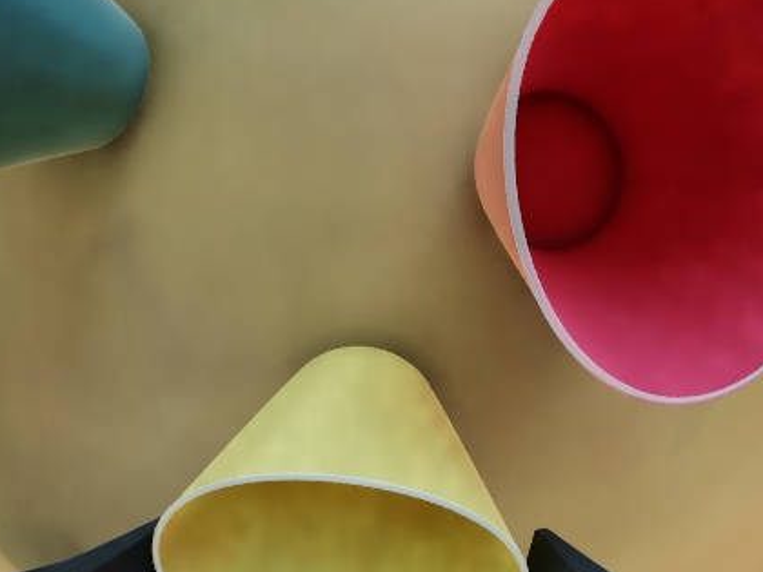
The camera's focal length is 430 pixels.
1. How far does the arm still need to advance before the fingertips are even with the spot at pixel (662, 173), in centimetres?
The spot at pixel (662, 173) is 4.3 cm ahead.
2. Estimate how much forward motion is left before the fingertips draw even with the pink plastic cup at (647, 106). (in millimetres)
That'd be 40 mm.
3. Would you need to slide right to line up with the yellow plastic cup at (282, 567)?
nope
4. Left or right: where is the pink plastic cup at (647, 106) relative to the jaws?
Right, judging by the image.
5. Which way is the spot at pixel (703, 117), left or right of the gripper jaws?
Looks like right.
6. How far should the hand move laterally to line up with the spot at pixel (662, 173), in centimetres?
Just about 9.3 cm to the right.
